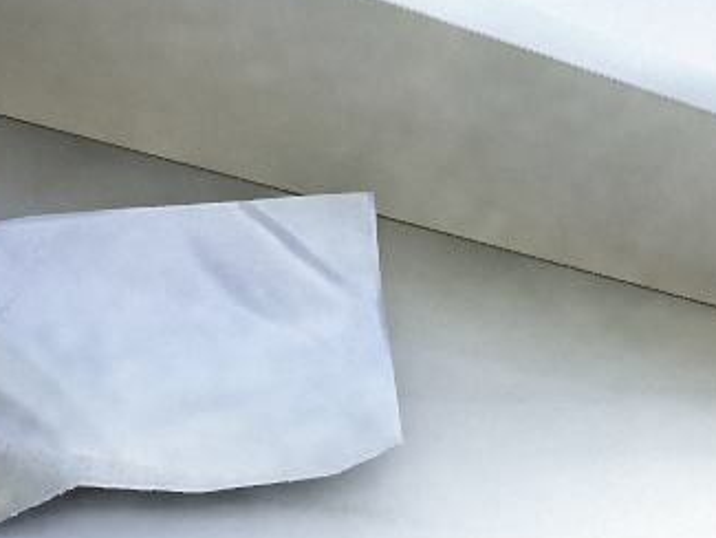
1. Going by depth from the camera, is the spot at column 25, row 506 the nearer one relative to the spot at column 708, row 62? Write 1 for yes and 0 for no.
1
2. Going by depth from the camera, is the spot at column 602, row 144 the nearer one relative to the spot at column 1, row 351? Write 1 for yes and 0 for no.
0
3. Going by depth from the camera, is the spot at column 18, row 466 the nearer one relative to the spot at column 523, row 146? Write 1 for yes and 0 for no.
1
4. Please report the distance between the lens and the spot at column 430, row 62. Report lengths in inches.
roughly 11.0 inches
5. For the log: distance between the spot at column 25, row 506 and the spot at column 1, row 351, in inches?
roughly 1.7 inches
6. How far does the spot at column 18, row 466 sit from the spot at column 523, row 146, in inches?
roughly 7.4 inches
